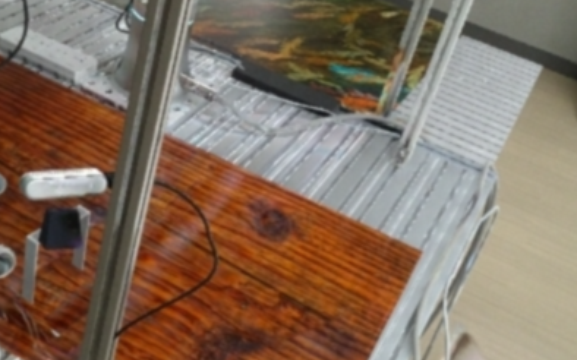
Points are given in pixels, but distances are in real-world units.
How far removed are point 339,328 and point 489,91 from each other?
1200 mm

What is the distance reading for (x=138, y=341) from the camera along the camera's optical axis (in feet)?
3.78

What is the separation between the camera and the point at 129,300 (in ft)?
3.97

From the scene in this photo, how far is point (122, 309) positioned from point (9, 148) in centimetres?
65.8

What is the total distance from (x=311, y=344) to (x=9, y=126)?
2.274ft

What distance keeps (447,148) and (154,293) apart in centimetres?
96.6

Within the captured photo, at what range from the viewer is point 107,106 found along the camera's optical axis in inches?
63.56

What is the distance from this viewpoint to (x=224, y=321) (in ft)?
4.03

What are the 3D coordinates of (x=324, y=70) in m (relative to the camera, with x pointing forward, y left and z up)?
(2.146, -0.093, 0.284)

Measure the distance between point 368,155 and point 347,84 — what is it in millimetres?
462

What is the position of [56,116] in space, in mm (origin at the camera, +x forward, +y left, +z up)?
(1545, 444, 122)

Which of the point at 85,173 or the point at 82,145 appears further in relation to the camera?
the point at 82,145

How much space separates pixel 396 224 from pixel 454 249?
112 mm

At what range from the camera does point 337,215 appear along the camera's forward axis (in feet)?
4.94

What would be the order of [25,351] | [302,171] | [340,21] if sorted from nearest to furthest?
[25,351] → [302,171] → [340,21]

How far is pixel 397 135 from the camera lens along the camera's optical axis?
5.872 feet

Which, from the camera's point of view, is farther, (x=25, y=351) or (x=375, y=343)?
(x=375, y=343)

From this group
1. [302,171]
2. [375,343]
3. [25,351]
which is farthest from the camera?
[302,171]

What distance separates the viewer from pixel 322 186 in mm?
1572

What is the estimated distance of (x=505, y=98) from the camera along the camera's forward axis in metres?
2.26

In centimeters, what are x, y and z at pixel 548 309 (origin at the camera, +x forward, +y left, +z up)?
(265.9, -81.1, -40.5)

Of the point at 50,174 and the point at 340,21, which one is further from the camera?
the point at 340,21

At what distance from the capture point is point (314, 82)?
2081 millimetres
